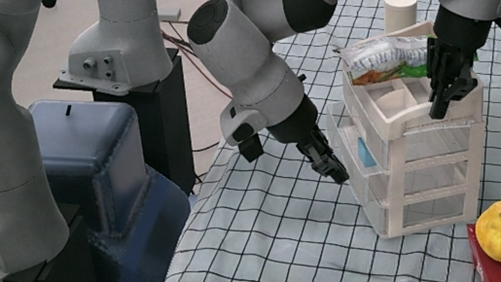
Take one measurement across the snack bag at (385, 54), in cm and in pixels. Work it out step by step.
Actual size ≈ 6.5 cm
Edges: (383, 37), (389, 80)
Size in the image = √((389 − 383)² + (80 − 37)²) = 43 px
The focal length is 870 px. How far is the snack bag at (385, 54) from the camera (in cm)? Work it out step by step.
Depth = focal length × actual size ÷ size in the image = 870 × 6.5 ÷ 43 = 131.5 cm
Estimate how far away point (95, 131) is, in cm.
153.7
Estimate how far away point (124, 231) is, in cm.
156.1
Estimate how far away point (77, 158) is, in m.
1.471
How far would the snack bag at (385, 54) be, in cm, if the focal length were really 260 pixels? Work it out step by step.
Depth = focal length × actual size ÷ size in the image = 260 × 6.5 ÷ 43 = 39.3 cm
